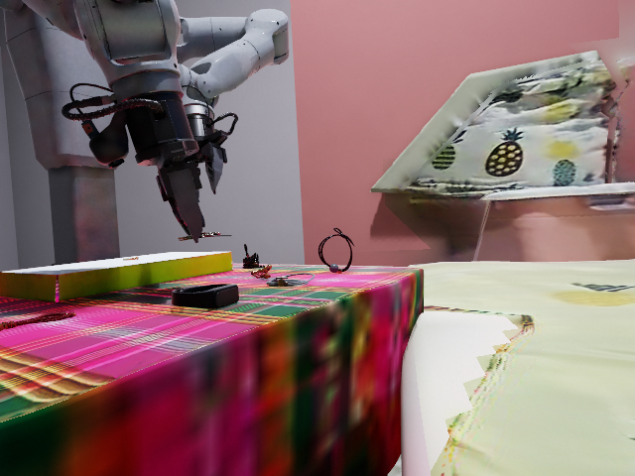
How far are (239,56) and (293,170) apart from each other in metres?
1.48

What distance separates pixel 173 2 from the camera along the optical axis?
486 millimetres

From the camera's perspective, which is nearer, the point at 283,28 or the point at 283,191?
the point at 283,28

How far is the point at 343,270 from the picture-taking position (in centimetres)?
61.2

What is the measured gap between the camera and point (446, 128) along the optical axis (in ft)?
4.17

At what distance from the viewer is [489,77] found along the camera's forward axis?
1.24 metres

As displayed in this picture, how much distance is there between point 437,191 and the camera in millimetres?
1288

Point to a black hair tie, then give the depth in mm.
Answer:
(334, 268), 602 mm

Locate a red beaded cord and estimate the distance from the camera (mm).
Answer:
(63, 315), 391 mm

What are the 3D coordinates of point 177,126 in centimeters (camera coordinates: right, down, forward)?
(-16.0, -12.7, 48.4)

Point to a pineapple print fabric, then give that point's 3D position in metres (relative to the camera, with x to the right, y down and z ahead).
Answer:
(536, 141), at (0.639, -0.282, 1.241)

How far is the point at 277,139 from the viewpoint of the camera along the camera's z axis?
2.43 meters

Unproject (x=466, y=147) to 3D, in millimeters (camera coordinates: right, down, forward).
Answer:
(445, -271, 1268)

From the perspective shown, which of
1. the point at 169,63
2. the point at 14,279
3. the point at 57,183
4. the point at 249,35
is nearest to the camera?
the point at 169,63

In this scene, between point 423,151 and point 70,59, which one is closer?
point 70,59

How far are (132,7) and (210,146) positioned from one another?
0.35 m

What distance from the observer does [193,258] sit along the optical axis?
2.141 ft

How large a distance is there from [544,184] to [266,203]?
155.1 centimetres

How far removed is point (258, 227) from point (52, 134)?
1.65m

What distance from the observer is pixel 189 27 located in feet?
3.42

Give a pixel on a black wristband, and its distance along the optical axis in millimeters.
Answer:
(225, 295), 403 millimeters
